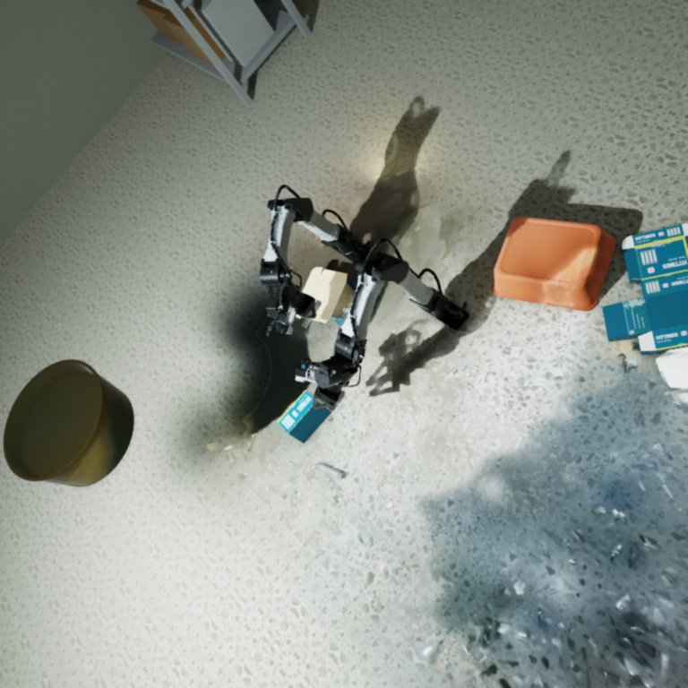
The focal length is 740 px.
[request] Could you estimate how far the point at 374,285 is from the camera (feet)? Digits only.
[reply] 6.6
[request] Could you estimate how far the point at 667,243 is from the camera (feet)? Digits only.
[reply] 6.9
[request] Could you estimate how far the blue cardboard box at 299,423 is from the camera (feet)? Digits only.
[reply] 7.6
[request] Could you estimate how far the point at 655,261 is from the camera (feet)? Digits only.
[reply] 6.9
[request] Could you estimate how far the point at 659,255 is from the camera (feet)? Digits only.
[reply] 6.9
